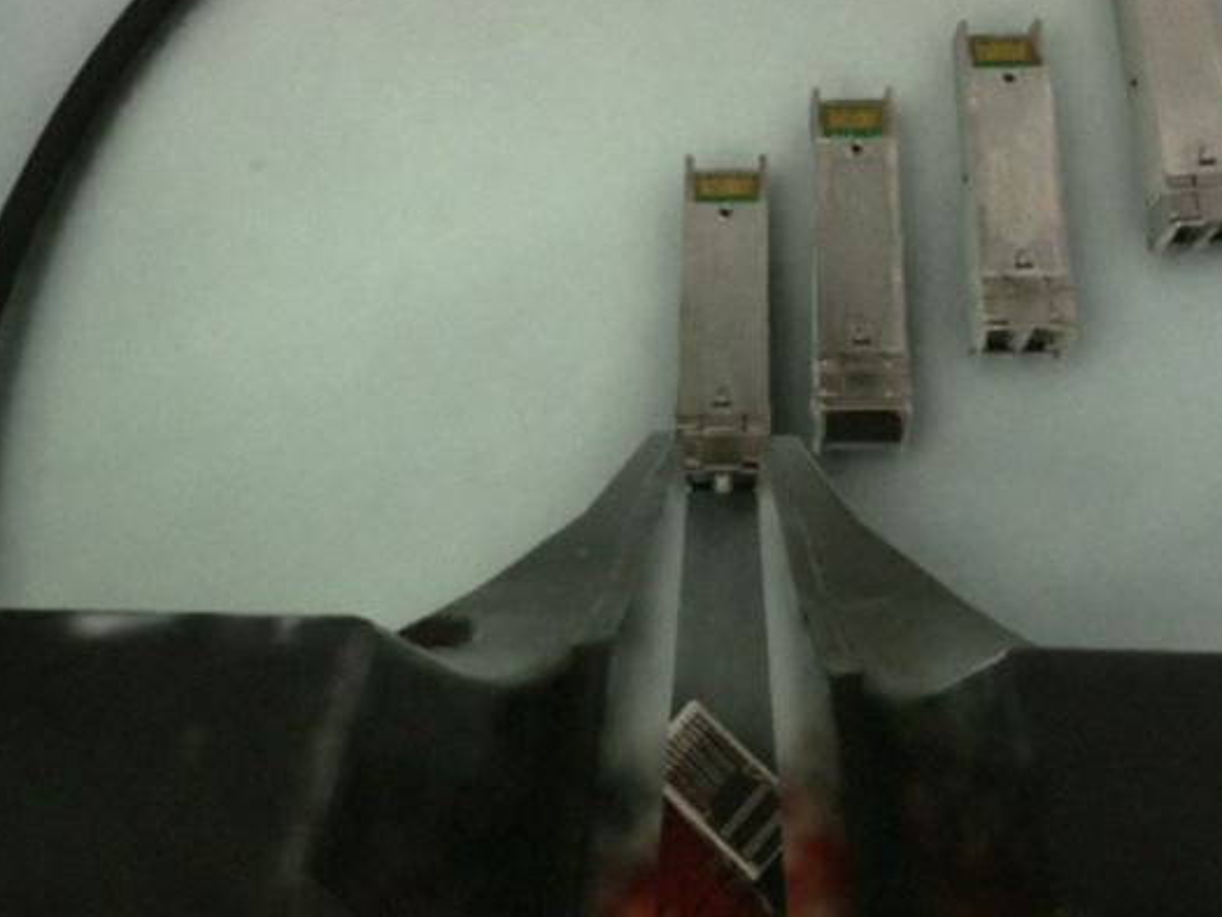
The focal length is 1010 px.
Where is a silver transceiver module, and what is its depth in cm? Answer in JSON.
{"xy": [729, 287], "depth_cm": 15.6}
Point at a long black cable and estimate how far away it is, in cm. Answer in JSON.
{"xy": [47, 168], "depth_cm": 17.7}
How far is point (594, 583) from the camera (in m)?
0.090
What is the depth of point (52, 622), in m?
0.038
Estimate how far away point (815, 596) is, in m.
0.089
